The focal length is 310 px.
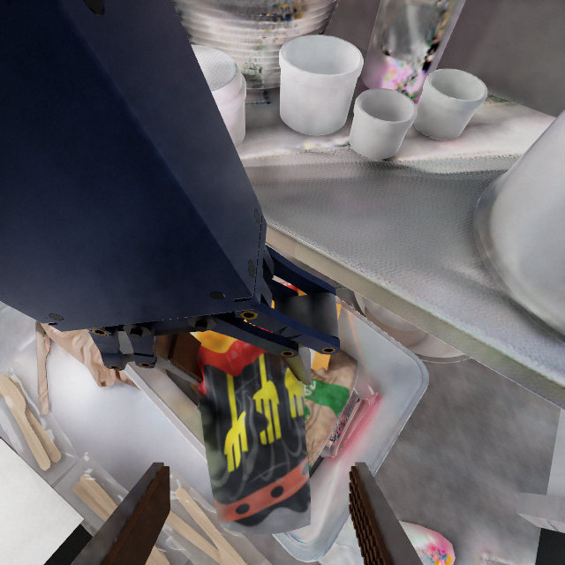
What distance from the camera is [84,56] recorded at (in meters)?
0.044

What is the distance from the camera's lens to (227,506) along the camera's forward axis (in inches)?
6.50

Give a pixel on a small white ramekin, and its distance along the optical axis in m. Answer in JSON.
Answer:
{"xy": [385, 125], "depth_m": 0.248}

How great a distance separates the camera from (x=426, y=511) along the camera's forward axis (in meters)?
0.413

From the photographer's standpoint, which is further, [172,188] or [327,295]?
[327,295]

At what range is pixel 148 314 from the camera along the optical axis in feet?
0.344

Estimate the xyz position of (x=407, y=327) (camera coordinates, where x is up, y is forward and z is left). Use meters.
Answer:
(-0.066, 0.464, -0.185)

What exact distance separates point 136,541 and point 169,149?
122mm

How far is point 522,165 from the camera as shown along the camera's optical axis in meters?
0.214

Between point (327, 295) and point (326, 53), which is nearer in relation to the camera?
point (327, 295)

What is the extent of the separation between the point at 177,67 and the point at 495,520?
1.916 ft

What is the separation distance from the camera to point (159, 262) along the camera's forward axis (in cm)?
8.2

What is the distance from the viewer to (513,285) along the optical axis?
8.32 inches

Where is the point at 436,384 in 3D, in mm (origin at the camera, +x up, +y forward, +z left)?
(-162, 497, -245)

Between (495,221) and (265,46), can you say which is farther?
(265,46)

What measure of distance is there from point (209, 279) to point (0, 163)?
4.8 cm

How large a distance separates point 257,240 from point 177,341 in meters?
0.093

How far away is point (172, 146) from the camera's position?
61 millimetres
